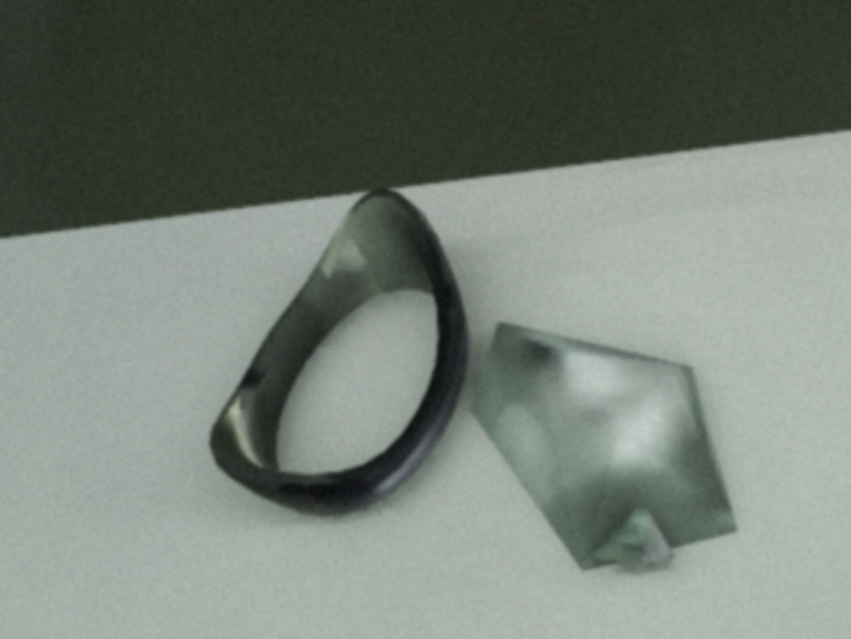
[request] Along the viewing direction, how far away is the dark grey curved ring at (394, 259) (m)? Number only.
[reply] 0.835
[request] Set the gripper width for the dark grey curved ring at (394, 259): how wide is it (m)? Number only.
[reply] 0.118
